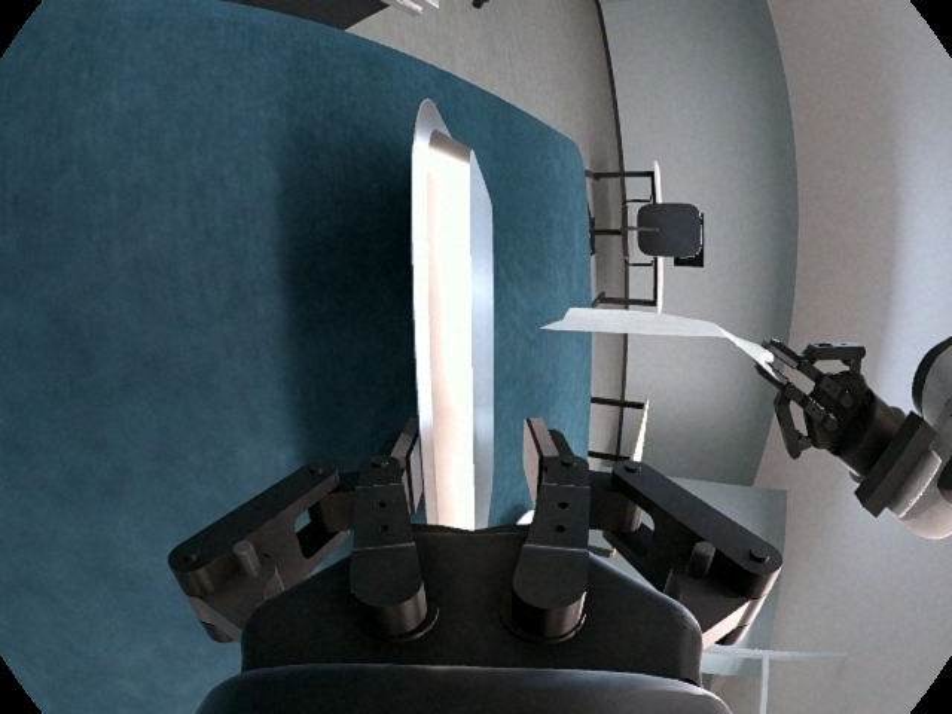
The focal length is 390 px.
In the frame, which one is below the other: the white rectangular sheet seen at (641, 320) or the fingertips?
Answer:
The fingertips.
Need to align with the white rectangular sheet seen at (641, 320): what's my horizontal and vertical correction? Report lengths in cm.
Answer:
15.7 right, then 2.7 up
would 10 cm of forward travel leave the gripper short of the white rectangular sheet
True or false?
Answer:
True.
